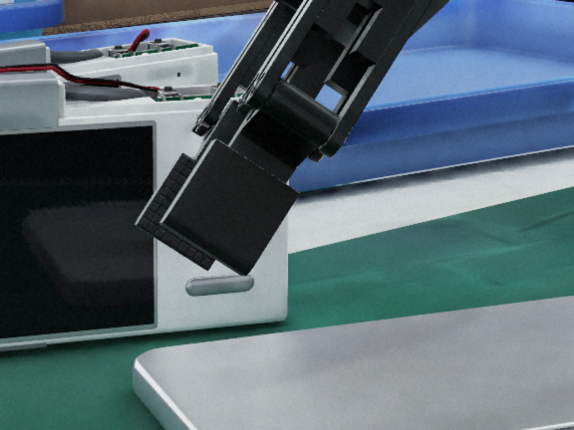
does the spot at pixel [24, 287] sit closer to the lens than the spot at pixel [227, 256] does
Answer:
nope
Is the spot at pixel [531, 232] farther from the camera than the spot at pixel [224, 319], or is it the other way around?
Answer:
the spot at pixel [531, 232]
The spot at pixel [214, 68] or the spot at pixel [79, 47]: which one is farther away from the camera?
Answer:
the spot at pixel [79, 47]
